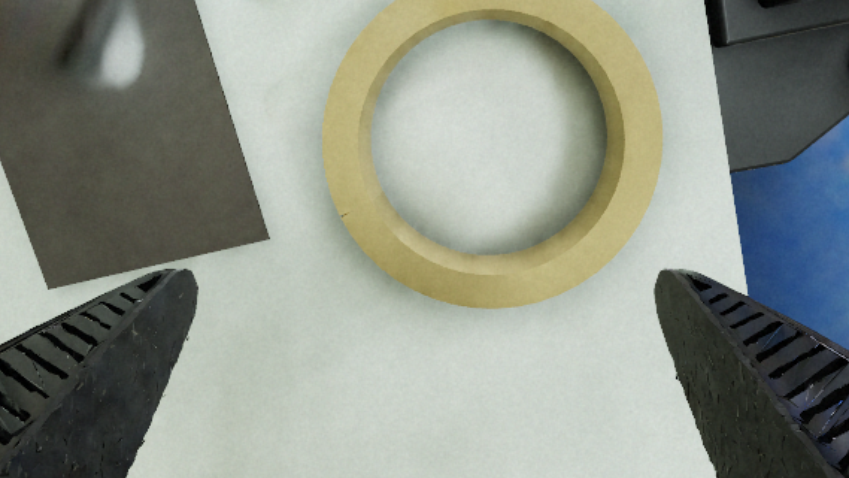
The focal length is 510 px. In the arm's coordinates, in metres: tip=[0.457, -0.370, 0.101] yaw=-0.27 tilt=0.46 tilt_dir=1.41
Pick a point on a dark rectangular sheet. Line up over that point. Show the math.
Dark rectangular sheet: at (170, 171)
Spot straight below the gripper: (441, 185)
Error right in the image ≈ -0.091 m
Error up in the image ≈ 0.005 m
Image right, in the arm's axes = (cos(yaw), sin(yaw)) = (cos(-0.27), sin(-0.27)) = (0.964, -0.267)
Image up, in the arm's axes = (-sin(yaw), cos(yaw)) = (0.267, 0.964)
Move = error right · image right + error up · image up = -0.091 · (0.964, -0.267) + 0.005 · (0.267, 0.964) = (-0.086, 0.029) m
New position = tip + move = (0.457, -0.370) + (-0.086, 0.029) = (0.371, -0.341) m
Distance to move = √((-0.086)² + 0.029²) = 0.091 m
Lined up before the move (within 0.02 m)? 0.091 ≥ 0.02, so no
